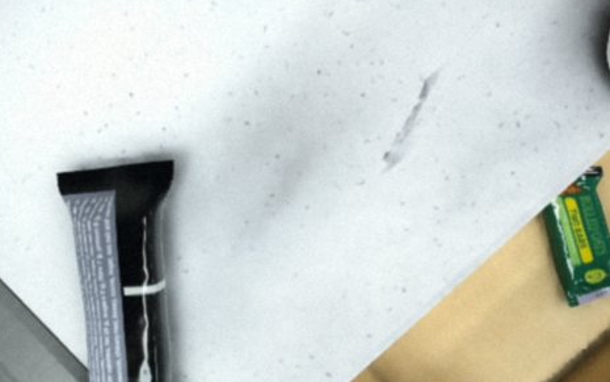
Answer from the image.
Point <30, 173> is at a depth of 18.5 cm.
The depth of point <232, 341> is 18.6 cm.
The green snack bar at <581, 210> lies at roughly 32.5 cm from the camera.
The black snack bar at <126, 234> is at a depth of 16.5 cm.
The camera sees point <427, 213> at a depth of 18.9 cm.
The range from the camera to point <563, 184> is 19.1 cm.
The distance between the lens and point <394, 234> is 18.9 cm.
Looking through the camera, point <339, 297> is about 18.8 cm away.
